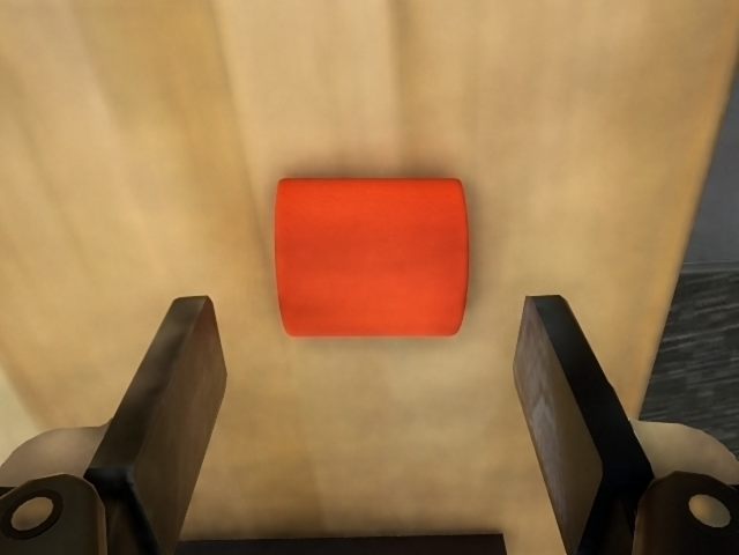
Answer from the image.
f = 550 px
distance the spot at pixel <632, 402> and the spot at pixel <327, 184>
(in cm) Best guess: 10.7 centimetres.
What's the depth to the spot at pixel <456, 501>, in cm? The spot at pixel <456, 501> sits about 18.0 centimetres away.
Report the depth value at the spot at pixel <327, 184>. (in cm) That's 11.4 centimetres.
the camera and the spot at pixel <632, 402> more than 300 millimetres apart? no
